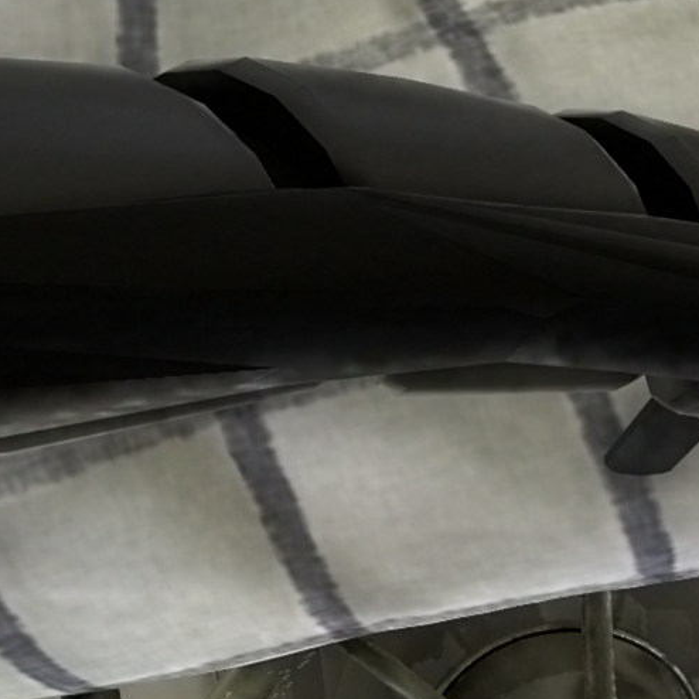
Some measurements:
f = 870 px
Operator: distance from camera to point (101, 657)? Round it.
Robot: 0.10m.
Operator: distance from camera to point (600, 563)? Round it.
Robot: 0.10m.
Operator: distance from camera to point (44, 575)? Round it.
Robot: 0.10m.
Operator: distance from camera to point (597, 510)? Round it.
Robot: 0.10m.
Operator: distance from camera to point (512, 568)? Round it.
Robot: 0.10m.
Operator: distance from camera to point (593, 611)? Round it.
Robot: 0.23m.
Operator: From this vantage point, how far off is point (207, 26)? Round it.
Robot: 0.11m.
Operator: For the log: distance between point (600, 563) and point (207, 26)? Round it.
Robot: 0.08m.
